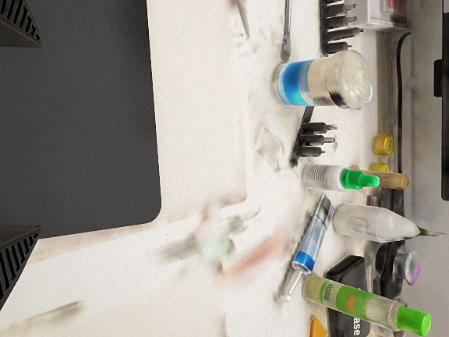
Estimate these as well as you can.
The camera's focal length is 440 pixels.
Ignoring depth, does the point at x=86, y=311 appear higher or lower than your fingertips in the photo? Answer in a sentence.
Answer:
The point at x=86, y=311 is lower in the photo.
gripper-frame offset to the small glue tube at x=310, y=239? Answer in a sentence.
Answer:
It's 19.3 cm to the right, 10.2 cm down and 27.0 cm forward in the gripper's frame.
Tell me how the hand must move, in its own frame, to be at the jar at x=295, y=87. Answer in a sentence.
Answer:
You'd move 16.5 cm to the right, 5.3 cm up and 21.8 cm forward.
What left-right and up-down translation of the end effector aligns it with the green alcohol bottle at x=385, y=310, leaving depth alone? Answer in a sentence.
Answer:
To aim the arm at the green alcohol bottle at x=385, y=310, jog it 25.5 cm to the right and 16.1 cm down.
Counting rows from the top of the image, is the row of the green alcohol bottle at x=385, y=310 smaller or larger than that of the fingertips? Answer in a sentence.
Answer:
The row number is larger for the green alcohol bottle at x=385, y=310.
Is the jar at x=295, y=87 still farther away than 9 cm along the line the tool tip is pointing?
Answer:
Yes
